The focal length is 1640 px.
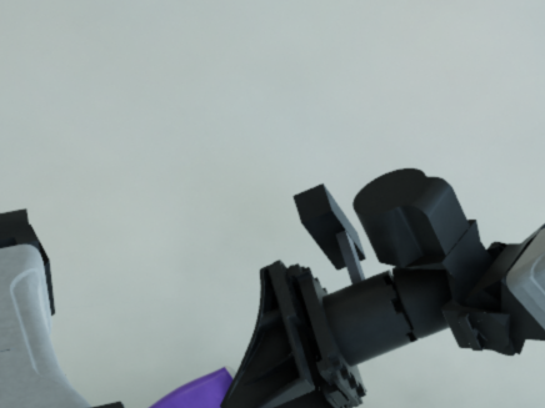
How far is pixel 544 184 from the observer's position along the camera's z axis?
1512mm

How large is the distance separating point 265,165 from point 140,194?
120 mm

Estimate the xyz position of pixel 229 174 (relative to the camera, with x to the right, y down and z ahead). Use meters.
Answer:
(-0.040, -0.028, 1.505)

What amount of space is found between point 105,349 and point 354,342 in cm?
26.1

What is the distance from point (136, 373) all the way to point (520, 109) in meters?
0.479

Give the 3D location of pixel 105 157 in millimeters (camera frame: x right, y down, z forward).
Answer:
(-154, -43, 1513)

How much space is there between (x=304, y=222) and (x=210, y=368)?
0.639 feet

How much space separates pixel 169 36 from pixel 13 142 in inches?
8.11

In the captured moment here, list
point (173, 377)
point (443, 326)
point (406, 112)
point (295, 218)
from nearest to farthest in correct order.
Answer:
point (443, 326), point (173, 377), point (295, 218), point (406, 112)

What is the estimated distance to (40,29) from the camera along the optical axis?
5.341ft

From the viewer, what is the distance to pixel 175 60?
1.605 m

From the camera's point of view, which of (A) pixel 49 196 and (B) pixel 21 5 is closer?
(A) pixel 49 196

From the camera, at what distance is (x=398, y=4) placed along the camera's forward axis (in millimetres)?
1675

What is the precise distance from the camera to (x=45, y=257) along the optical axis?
96.2 cm

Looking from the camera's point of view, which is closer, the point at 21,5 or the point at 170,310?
the point at 170,310

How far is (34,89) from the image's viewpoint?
61.81 inches

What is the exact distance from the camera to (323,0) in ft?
5.493

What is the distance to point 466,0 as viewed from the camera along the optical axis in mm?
1683

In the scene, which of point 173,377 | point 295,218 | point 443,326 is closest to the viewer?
point 443,326

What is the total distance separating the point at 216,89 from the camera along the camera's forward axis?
1.580 metres

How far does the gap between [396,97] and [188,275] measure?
300mm

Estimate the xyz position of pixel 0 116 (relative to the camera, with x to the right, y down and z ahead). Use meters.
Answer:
(-0.255, -0.082, 1.543)
